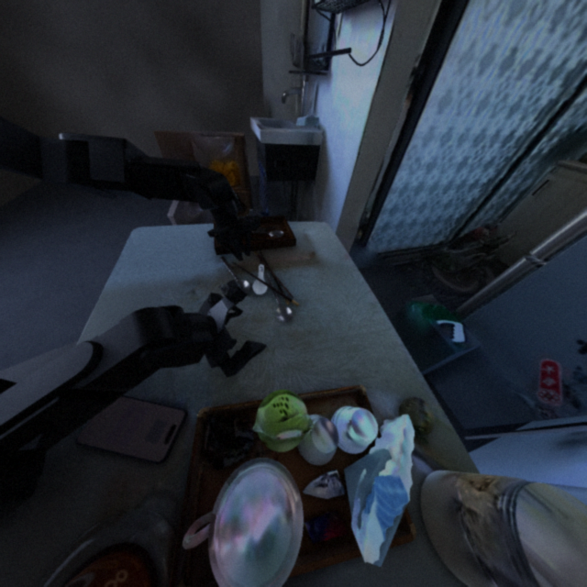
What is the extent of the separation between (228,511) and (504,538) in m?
0.264

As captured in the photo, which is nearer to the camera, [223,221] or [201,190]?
[201,190]

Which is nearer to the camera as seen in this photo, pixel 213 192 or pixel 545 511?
pixel 545 511

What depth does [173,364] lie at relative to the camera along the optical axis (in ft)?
0.828

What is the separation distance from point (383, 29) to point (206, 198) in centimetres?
78.8

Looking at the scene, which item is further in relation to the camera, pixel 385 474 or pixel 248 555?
pixel 385 474

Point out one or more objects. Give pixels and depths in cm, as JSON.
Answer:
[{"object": "phone", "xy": [135, 433], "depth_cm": 30.1}]

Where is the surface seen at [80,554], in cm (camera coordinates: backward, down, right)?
(-21.9, 31.0, -25.4)

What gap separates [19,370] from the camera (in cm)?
62.4

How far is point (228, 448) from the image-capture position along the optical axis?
296 millimetres

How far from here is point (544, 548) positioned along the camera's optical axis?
0.160 metres

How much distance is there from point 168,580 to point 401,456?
31.1 centimetres

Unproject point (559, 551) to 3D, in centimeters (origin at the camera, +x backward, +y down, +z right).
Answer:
(-16.0, 22.4, 23.2)

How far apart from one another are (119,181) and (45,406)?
1.447 feet

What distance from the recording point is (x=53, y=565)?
0.727 ft

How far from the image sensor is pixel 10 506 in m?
0.198

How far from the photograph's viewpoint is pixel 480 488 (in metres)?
0.213

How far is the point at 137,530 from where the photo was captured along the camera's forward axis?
9.22 inches
